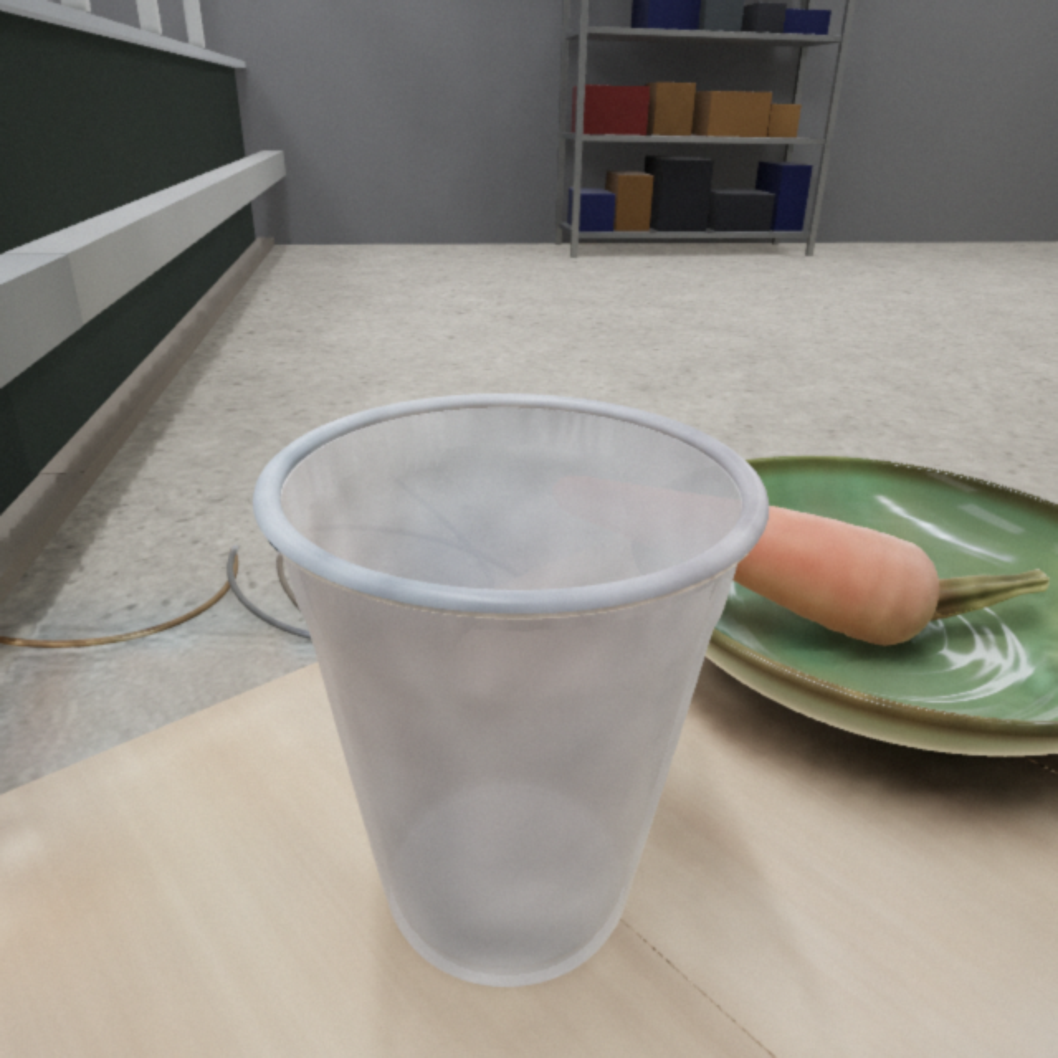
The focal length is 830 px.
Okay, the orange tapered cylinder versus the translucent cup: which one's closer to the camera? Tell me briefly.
the translucent cup
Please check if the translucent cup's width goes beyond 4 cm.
yes
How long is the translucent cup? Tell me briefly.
About 12.2 cm, I think.
